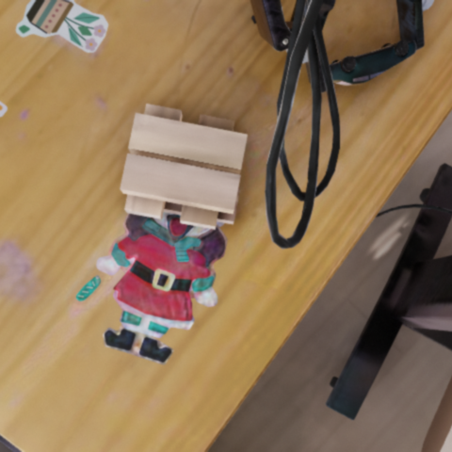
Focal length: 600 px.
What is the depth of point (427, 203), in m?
1.32
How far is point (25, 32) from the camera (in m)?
0.44
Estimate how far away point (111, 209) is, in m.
0.43
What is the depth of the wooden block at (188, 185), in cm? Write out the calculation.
True size ≈ 7.5 cm
Endpoints: (123, 173), (237, 194)
Apparent size = √((237 − 123)² + (194 − 173)²) = 116 px
Depth = focal length × true size / apparent size = 600 × 7.5 / 116 = 38.8 cm
